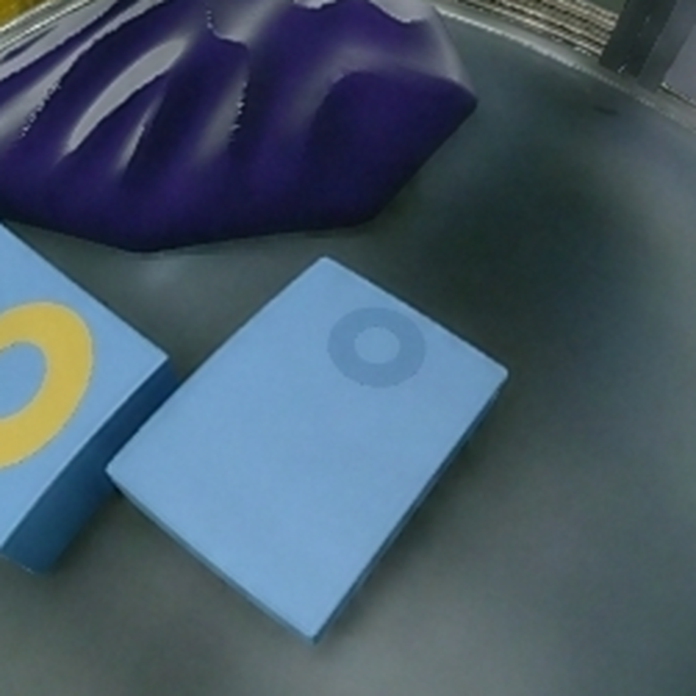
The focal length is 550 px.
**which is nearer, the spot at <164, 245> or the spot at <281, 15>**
spot at <164, 245>

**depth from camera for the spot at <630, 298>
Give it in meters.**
0.127

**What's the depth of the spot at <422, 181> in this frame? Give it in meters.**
0.145

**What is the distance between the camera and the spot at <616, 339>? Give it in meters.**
0.118

